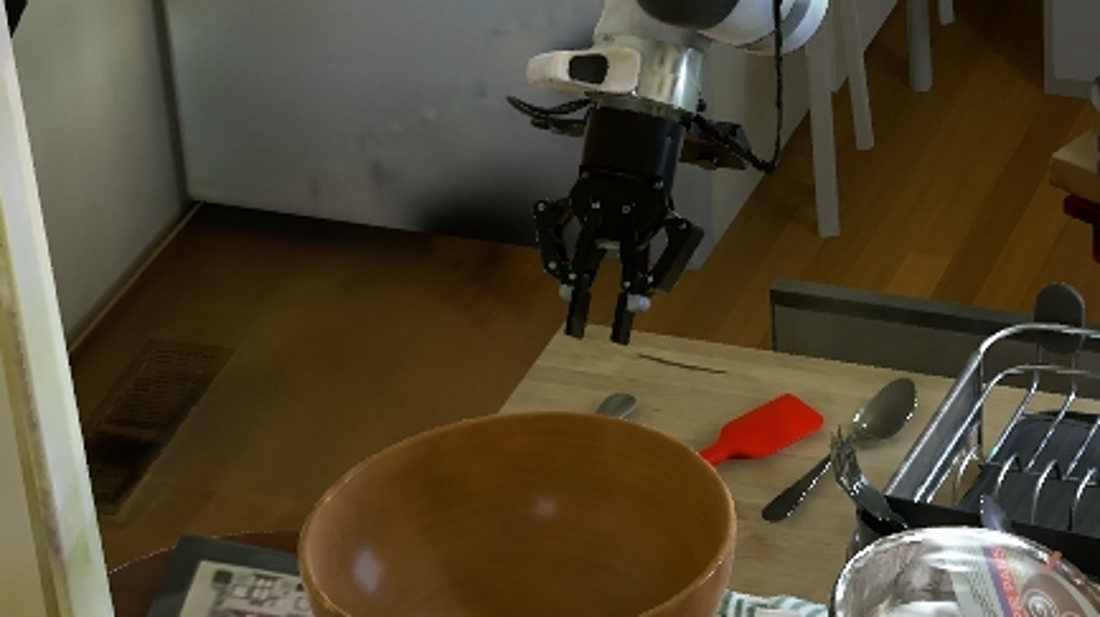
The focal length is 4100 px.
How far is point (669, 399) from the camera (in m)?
3.273
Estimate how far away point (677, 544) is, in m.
2.697
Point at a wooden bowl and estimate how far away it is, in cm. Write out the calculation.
Pixel: (527, 615)
Edges: (302, 577), (728, 577)
Apparent span = 728 - 302 = 426 px
Actual span ≈ 28.0 cm
Distance from the camera = focal length * actual span / apparent span = 4100 * 28.0 / 426 = 269.5 cm
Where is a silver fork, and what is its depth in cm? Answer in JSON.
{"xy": [882, 511], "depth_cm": 285.8}
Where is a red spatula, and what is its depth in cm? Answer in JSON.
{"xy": [748, 437], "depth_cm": 320.5}
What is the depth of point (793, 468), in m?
3.181
